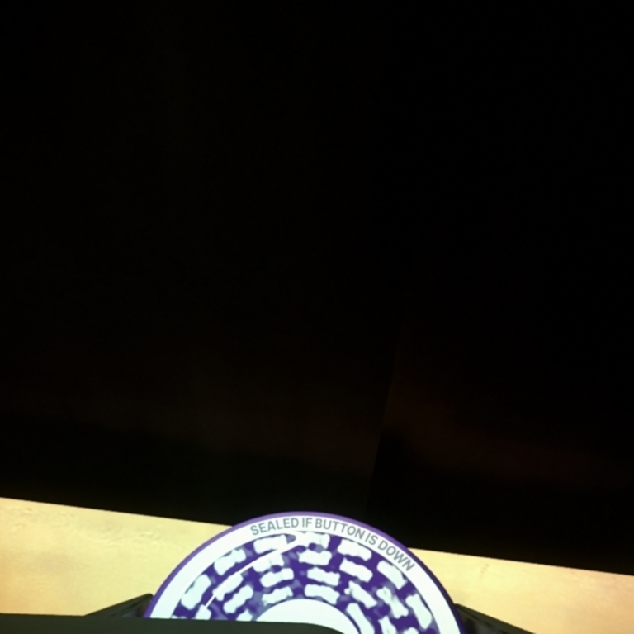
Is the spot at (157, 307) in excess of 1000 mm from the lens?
No

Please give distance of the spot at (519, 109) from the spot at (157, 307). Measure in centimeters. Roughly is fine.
34 cm

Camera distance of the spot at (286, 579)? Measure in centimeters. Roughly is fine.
Looks like 14 cm.

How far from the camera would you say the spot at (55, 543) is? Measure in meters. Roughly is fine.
That's 0.34 m.

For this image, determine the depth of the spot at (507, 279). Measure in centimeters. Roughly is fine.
Somewhere near 57 cm.

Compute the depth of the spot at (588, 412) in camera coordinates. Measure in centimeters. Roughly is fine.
About 64 cm.

